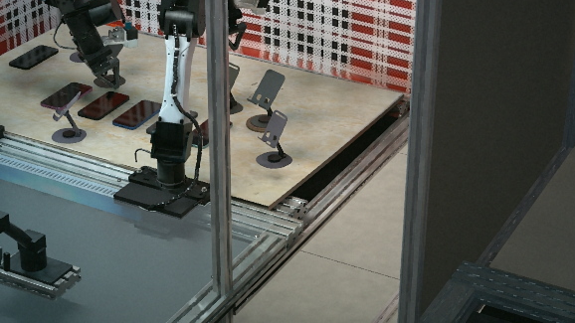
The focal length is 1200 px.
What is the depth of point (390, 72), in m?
3.326
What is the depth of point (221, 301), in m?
2.401
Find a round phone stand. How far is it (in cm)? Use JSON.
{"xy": [277, 127], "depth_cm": 286.5}
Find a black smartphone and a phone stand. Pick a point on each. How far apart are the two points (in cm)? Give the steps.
Black smartphone: at (90, 110), depth ~ 311.1 cm
Phone stand: at (253, 122), depth ~ 306.2 cm
Gap in the image plane ~ 42.5 cm
Depth gap = 311.1 - 306.2 = 4.9 cm
Distance = sqrt(gap in the image plane**2 + depth gap**2) = sqrt(42.5**2 + 4.9**2) = 42.8 cm
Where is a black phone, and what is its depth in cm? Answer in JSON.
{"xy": [44, 54], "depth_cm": 342.8}
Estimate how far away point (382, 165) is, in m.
3.054
